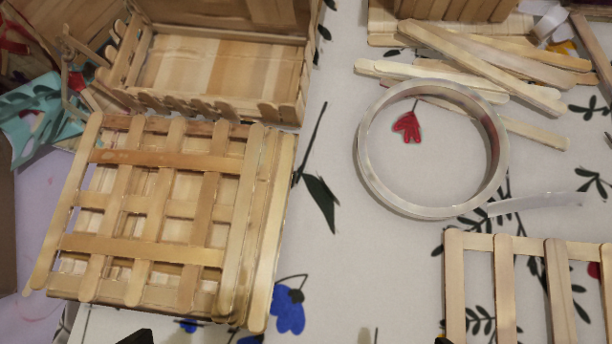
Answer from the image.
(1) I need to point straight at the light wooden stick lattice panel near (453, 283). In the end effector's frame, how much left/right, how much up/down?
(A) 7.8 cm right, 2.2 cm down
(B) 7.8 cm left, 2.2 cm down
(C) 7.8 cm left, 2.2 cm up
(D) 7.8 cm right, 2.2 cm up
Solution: A
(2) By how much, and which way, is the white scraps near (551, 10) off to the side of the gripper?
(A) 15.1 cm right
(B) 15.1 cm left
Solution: A
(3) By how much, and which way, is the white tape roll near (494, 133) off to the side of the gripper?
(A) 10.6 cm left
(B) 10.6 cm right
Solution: B
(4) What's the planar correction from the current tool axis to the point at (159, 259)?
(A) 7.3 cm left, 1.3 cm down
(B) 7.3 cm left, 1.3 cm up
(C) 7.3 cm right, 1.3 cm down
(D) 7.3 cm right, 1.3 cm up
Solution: A
